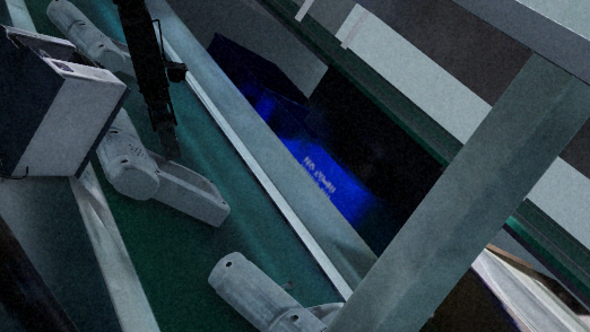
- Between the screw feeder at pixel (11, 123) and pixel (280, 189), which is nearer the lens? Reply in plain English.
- Between pixel (280, 189) and the screw feeder at pixel (11, 123), the one that comes first in depth is the screw feeder at pixel (11, 123).
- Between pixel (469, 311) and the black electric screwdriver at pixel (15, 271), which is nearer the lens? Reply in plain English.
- Between the black electric screwdriver at pixel (15, 271) and pixel (469, 311), the one that comes first in depth is the black electric screwdriver at pixel (15, 271).
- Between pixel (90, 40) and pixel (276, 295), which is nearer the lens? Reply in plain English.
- Between pixel (276, 295) and pixel (90, 40), the one that comes first in depth is pixel (276, 295).
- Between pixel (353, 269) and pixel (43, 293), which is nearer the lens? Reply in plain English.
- Between pixel (43, 293) and pixel (353, 269), the one that comes first in depth is pixel (43, 293).
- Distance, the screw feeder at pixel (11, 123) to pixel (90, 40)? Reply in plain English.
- From the screw feeder at pixel (11, 123) to pixel (90, 40) it is 635 millimetres.
